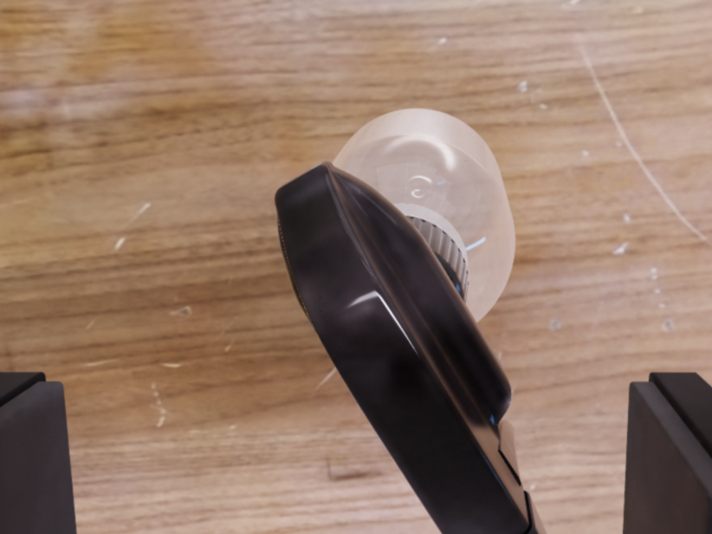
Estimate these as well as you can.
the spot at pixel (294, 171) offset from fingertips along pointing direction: 21 cm
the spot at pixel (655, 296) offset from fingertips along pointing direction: 22 cm
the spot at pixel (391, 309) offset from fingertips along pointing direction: 3 cm
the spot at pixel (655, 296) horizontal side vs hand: Right
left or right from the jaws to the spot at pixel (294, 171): Left
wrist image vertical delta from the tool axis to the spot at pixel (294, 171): Up 3 cm
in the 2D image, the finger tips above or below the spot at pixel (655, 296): Below
